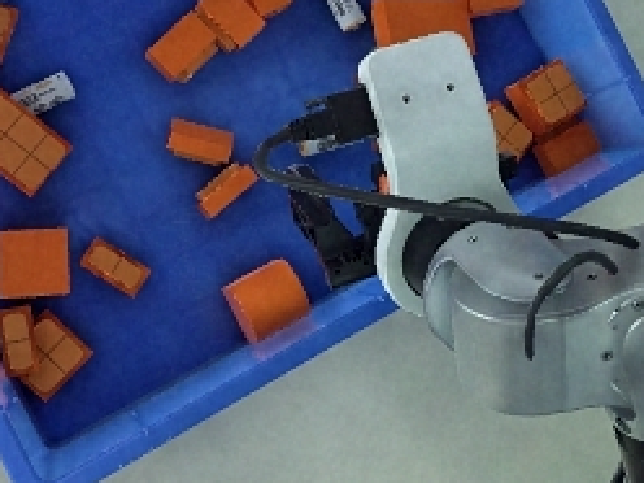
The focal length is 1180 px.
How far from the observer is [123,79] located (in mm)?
619

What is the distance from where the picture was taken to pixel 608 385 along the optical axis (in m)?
0.439

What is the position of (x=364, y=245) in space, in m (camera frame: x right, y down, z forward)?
(0.020, 0.002, 0.541)

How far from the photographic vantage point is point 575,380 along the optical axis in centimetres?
43.5

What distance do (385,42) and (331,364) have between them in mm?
174

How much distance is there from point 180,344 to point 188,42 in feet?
0.508

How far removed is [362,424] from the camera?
2.104 feet

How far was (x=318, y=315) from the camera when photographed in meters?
0.609

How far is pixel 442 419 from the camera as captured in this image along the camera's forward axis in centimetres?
65.1

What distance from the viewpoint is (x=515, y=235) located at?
18.16 inches

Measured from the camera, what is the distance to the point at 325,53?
0.645 m

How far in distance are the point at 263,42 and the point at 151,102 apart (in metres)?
0.068

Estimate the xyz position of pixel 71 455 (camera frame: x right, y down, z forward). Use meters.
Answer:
(-0.117, 0.100, 0.575)

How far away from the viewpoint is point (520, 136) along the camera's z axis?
0.653 meters

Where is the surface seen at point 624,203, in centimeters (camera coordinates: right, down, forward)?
(17.7, -2.2, 68.4)

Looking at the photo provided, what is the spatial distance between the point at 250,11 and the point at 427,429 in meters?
0.244
